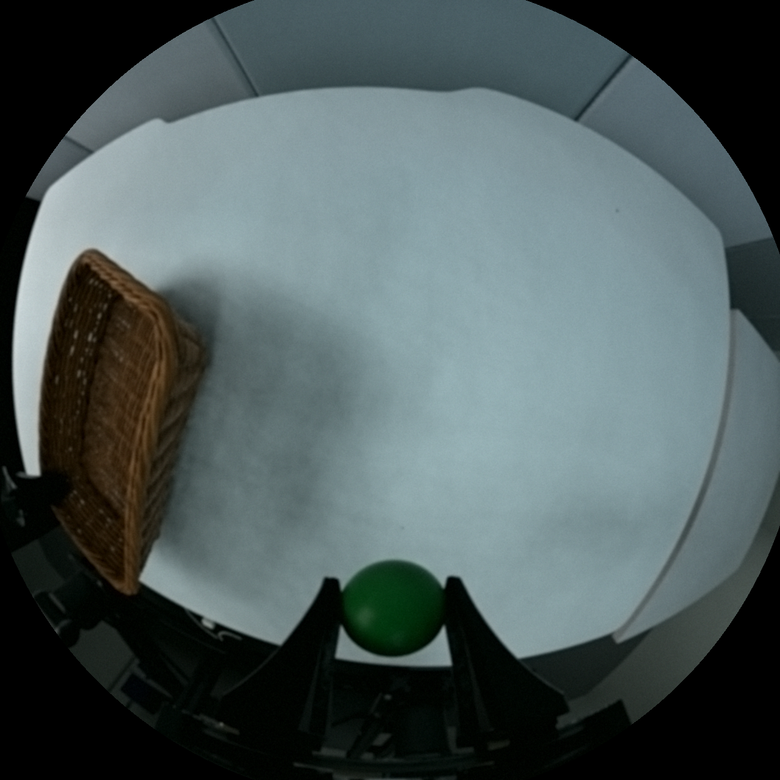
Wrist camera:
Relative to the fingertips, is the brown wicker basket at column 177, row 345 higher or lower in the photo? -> Higher.
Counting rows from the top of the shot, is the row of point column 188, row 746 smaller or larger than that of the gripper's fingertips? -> Larger.
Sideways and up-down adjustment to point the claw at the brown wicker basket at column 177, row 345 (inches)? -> 4.9 inches to the left, 3.7 inches up.
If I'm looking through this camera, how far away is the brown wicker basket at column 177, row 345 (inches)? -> Roughly 5.2 inches.
